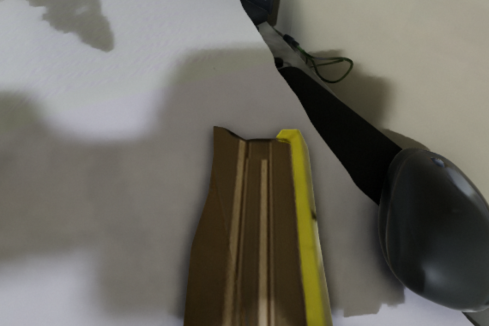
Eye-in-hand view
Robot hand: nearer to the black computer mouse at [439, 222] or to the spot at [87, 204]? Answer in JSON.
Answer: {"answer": "black computer mouse at [439, 222]"}
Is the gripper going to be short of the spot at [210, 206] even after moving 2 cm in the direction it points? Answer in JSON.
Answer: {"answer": true}
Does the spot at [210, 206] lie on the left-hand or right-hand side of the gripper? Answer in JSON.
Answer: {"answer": "left"}
